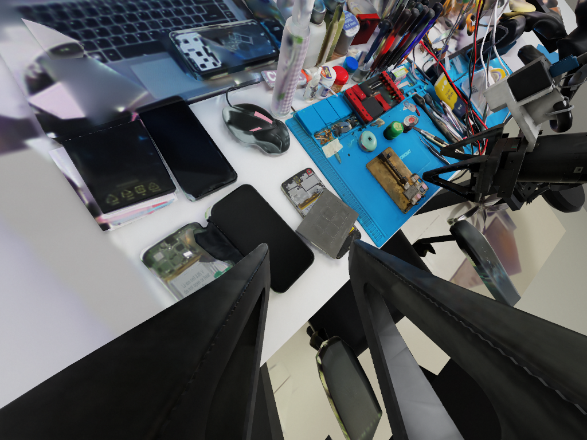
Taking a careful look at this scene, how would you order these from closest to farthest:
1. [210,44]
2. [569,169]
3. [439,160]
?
[569,169], [210,44], [439,160]

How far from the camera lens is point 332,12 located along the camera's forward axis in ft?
1.070

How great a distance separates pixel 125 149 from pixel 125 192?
0.059m

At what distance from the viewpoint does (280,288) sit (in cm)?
25.3

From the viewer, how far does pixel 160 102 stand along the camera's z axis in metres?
0.266

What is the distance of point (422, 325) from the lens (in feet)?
0.123

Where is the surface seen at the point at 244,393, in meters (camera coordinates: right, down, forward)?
(-0.014, 0.049, 0.050)

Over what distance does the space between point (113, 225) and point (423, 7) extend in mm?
597

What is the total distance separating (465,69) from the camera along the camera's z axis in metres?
0.497

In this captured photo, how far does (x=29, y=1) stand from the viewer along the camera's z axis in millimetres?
253

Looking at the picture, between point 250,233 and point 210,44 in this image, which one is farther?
point 210,44

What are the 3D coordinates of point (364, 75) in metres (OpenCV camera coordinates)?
(0.156, -0.318, 0.396)

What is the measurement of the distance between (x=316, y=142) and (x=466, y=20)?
64.6 centimetres

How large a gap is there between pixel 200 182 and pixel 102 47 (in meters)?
0.247

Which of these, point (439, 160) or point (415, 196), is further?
point (439, 160)

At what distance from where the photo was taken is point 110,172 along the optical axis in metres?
0.226

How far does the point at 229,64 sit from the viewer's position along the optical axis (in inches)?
11.82
